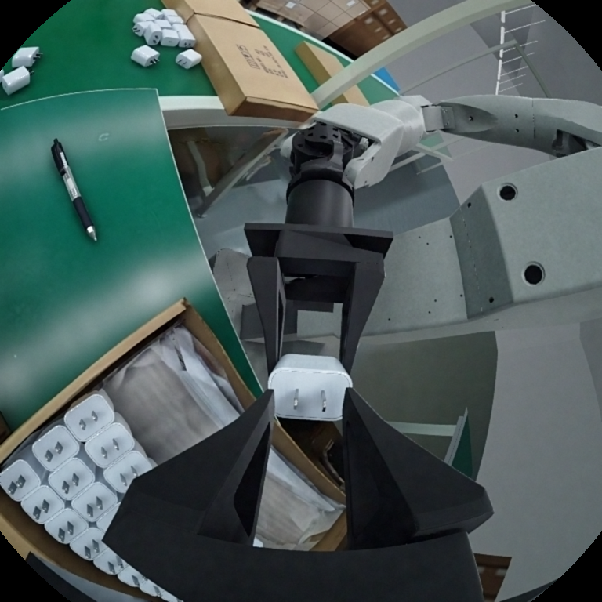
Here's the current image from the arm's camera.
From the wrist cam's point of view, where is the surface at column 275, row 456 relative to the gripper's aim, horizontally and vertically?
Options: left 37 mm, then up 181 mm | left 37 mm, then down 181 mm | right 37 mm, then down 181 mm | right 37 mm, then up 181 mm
left 37 mm, then down 181 mm
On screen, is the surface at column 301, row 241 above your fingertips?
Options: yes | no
yes
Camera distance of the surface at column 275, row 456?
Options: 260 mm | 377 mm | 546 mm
260 mm
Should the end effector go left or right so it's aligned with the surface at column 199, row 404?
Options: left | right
left
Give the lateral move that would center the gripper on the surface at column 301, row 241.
left 8 mm
